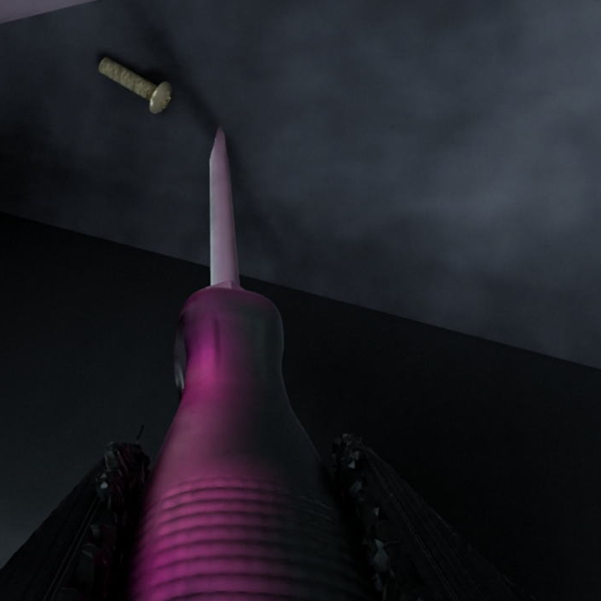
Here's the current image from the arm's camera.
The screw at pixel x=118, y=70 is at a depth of 10.1 inches.
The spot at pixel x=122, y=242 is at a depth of 11.4 inches.
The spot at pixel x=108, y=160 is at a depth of 10.9 inches.
